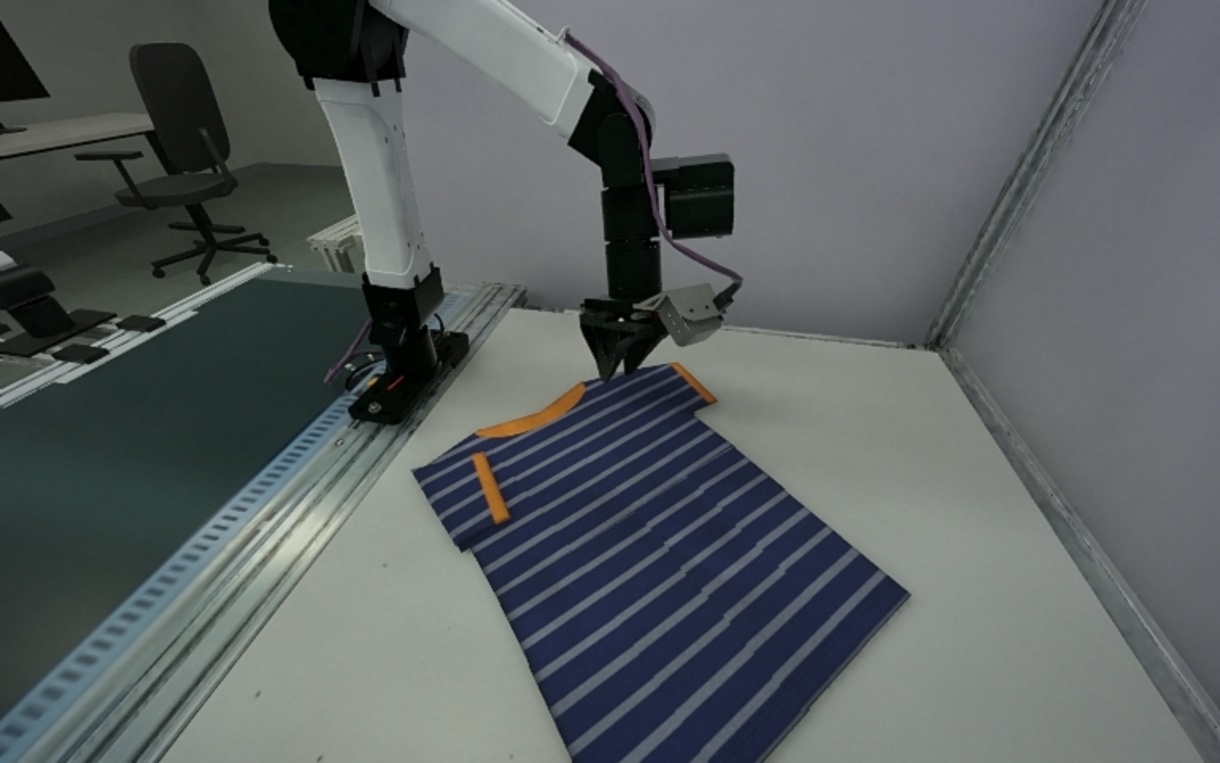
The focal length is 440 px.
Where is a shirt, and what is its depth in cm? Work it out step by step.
Pixel: (585, 555)
Edge pixels: (578, 384), (778, 745)
Apparent size = sqrt((778 - 578)^2 + (745 - 384)^2) = 413 px
Actual size: about 41.3 cm
Distance from the camera = focal length * actual size / apparent size = 440 * 41.3 / 413 = 44.0 cm
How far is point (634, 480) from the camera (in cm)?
48.0
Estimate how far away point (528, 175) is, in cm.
72.7
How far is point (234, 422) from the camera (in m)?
0.556
